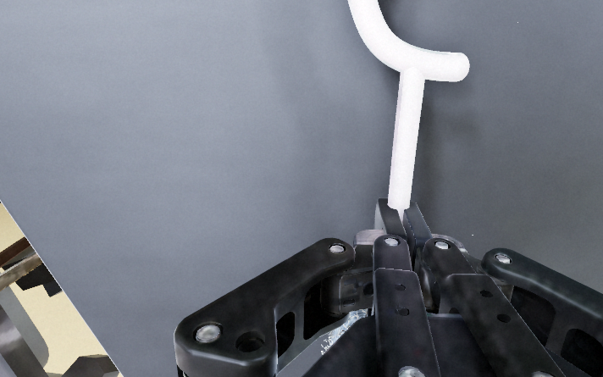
The distance from the camera to point (66, 53) comes out to 17.2 cm.
The distance between the lens and point (401, 363) is 7.1 cm.
The distance from point (168, 67) to point (448, 368) is 16.1 cm.
Of point (114, 180) and point (35, 340), the more remote from the camera is point (35, 340).
